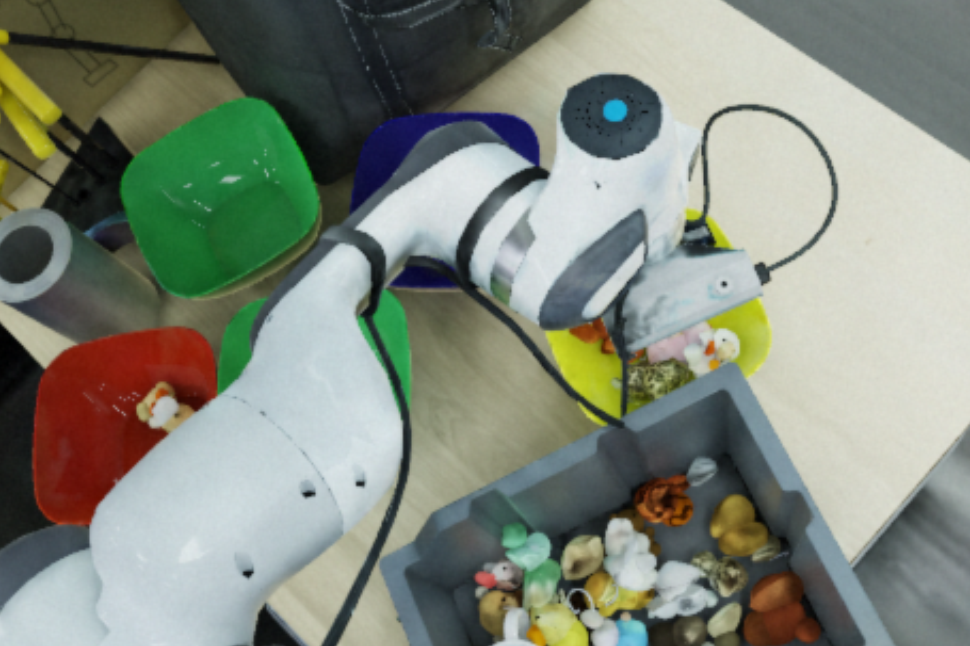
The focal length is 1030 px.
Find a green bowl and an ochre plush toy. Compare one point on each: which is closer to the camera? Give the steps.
Green bowl: pixel (237, 216), depth: about 116.7 cm
Ochre plush toy: pixel (728, 519), depth: about 94.6 cm
Depths: 94.6 < 116.7
Answer: ochre plush toy
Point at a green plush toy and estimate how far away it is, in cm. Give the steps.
Location: (536, 576)
Opposite edges: (520, 524), (547, 602)
Span in pixels = sqrt((547 - 520)^2 + (602 - 524)^2) = 83 px
Real span: about 7.6 cm
Depth = focal length * real span / span in pixels = 1030 * 7.6 / 83 = 94.3 cm
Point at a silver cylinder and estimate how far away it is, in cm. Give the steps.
Location: (107, 299)
Opposite edges: (43, 326), (94, 241)
Span in pixels = sqrt((94 - 43)^2 + (326 - 241)^2) = 99 px
Real span: about 10.1 cm
Depth = focal length * real span / span in pixels = 1030 * 10.1 / 99 = 105.1 cm
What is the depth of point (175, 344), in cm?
107.2
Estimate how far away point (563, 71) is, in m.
1.16
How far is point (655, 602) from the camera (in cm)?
95.1
